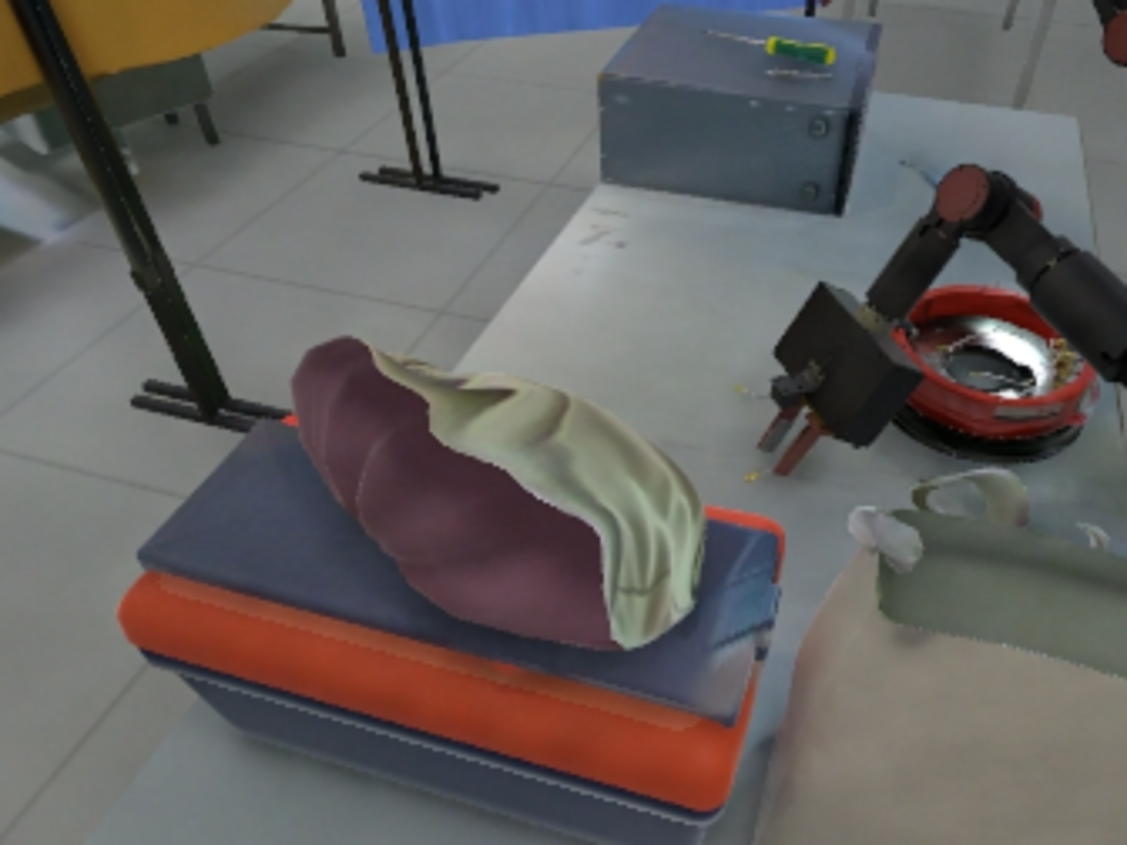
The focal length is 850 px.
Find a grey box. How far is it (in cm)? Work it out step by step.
Location: (695, 125)
Opposite edges: (597, 82), (864, 121)
Size in pixels = sqrt((864 - 597)^2 + (121 - 82)^2) = 270 px
Physical size ≈ 37.7 cm
Depth = focal length * physical size / size in pixels = 850 * 37.7 / 270 = 118.7 cm
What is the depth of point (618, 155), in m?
1.269
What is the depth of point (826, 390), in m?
0.787
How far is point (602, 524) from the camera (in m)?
0.433
